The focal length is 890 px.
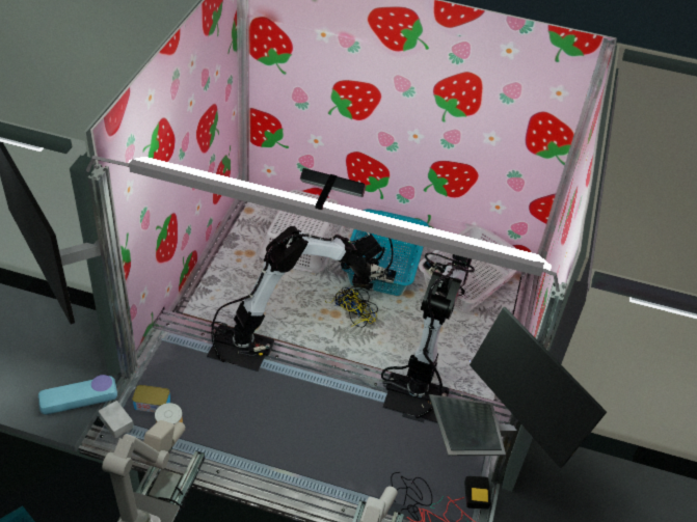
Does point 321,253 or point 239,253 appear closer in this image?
point 321,253

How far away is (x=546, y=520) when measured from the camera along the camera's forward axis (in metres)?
2.63

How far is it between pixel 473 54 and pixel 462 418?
124.7 cm

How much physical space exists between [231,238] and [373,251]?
0.66 m

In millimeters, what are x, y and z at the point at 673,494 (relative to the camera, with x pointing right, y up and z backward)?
(992, -713, -2722)

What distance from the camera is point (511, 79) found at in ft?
9.73

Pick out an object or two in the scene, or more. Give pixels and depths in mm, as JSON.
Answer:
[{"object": "black box", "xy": [478, 487], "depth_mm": 2644}, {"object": "rectangular tin", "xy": [150, 395], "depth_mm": 2772}, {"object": "white block", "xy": [115, 420], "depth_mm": 2703}]

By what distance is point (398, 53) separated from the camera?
3033 mm

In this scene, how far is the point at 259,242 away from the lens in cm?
336.8

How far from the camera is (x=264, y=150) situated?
11.419 feet

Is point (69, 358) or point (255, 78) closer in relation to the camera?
point (69, 358)

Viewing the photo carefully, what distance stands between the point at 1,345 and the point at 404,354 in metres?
1.34

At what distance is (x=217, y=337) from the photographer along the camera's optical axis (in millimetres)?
3004

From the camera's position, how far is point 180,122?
9.231 ft

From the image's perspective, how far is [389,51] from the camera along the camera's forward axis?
303.8 cm

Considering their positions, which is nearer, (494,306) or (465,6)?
(465,6)

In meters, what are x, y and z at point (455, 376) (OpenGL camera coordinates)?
(0.358, -0.385, -2.982)

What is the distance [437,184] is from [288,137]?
23.50 inches
